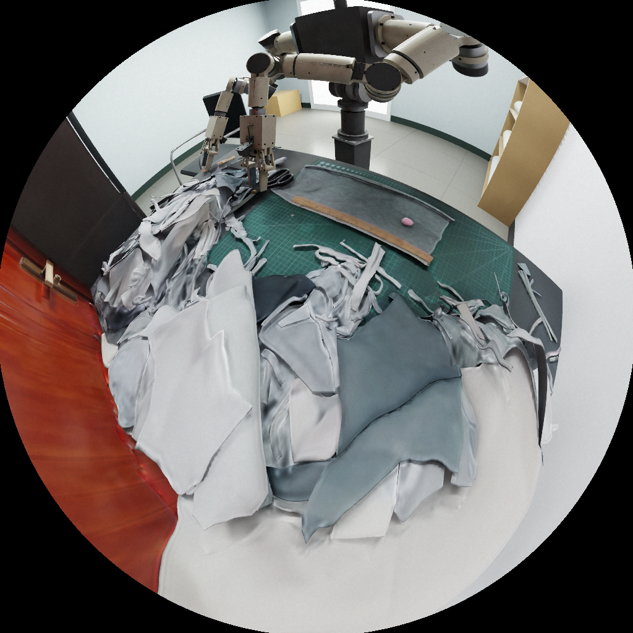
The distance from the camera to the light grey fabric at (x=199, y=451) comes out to 0.18 meters.
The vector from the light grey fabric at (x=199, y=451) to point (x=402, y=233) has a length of 0.48 meters.
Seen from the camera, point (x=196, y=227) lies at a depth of 0.43 meters.
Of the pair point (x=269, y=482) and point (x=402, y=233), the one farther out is point (x=402, y=233).
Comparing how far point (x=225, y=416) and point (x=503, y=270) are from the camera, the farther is point (x=503, y=270).
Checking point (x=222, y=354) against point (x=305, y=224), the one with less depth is point (x=222, y=354).
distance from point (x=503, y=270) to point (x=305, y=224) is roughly 0.45 meters
